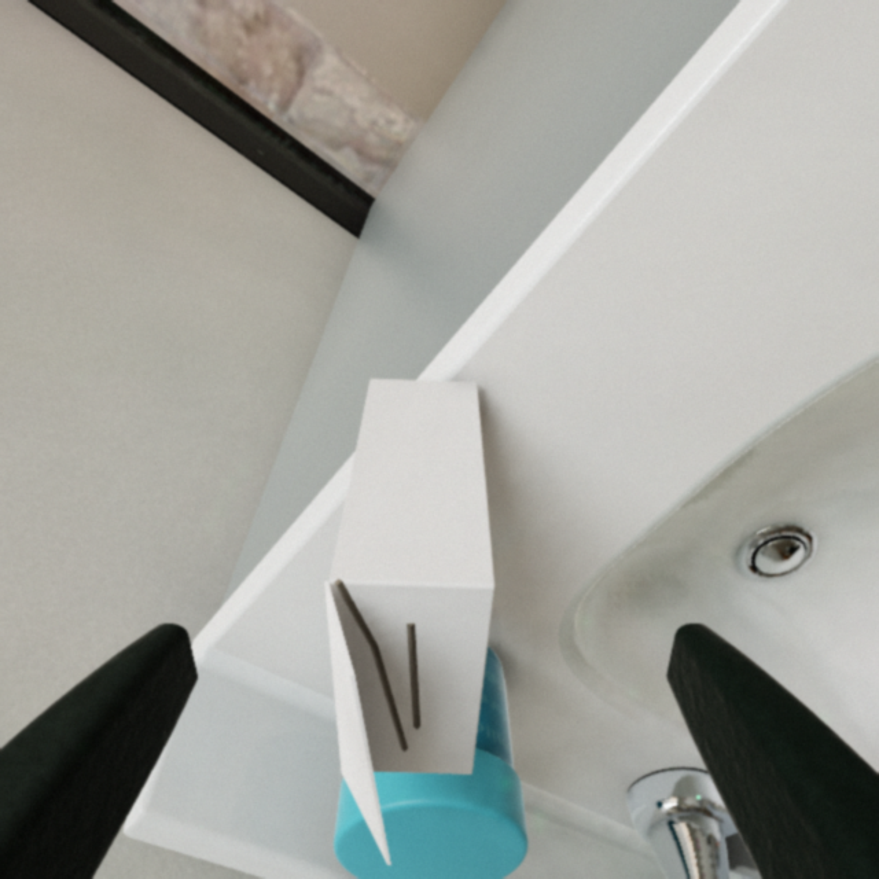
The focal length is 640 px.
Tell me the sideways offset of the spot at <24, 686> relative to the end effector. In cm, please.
Left by 16.2 centimetres.
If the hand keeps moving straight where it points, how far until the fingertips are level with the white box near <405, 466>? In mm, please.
70 millimetres.
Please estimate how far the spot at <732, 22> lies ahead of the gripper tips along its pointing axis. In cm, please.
11.6 centimetres.
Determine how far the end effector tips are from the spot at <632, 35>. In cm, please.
26.4 centimetres.
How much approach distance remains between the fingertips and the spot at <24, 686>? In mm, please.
111 millimetres.
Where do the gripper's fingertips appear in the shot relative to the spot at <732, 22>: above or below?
Below.
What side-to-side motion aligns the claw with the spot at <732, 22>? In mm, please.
Right by 78 millimetres.
